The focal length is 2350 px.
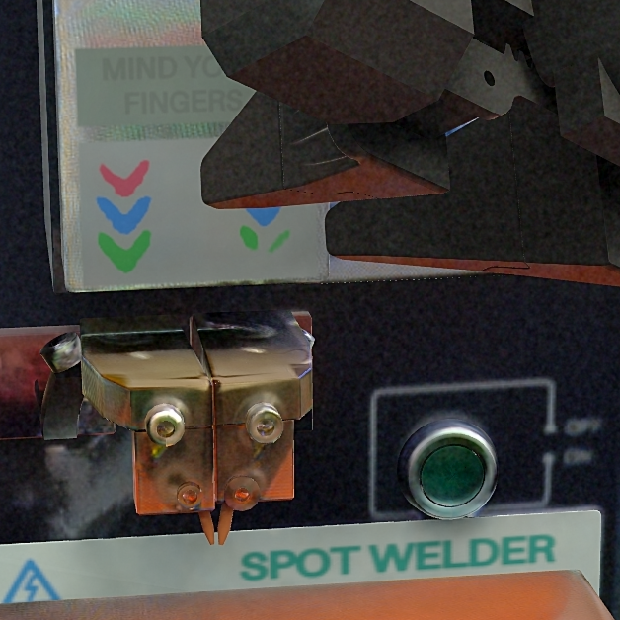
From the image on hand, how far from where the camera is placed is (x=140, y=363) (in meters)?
0.61

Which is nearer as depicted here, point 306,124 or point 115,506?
point 306,124

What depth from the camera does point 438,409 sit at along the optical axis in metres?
0.77

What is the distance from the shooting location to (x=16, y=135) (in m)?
0.72

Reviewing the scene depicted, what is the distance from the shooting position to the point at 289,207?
1.995 ft

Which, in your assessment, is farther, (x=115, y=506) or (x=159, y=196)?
(x=115, y=506)

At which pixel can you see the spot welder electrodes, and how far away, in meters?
(227, 399), 0.595 meters

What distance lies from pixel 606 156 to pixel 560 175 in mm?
54

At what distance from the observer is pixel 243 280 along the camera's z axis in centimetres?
61.2

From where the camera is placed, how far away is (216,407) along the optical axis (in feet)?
1.95

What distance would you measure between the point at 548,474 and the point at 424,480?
4.4 cm

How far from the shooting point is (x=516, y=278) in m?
0.76

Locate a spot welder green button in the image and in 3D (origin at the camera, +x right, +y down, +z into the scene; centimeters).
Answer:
[442, 481], at (4.3, 5.6, 76.3)

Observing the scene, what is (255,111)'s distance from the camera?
47.8 cm

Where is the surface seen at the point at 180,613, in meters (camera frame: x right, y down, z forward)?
(-0.039, 0.092, 0.712)

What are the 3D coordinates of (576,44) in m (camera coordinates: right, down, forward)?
(0.048, -0.048, 0.425)

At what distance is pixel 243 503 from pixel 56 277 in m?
0.09

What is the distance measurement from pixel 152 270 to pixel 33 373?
139 millimetres

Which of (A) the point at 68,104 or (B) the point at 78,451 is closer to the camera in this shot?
(A) the point at 68,104
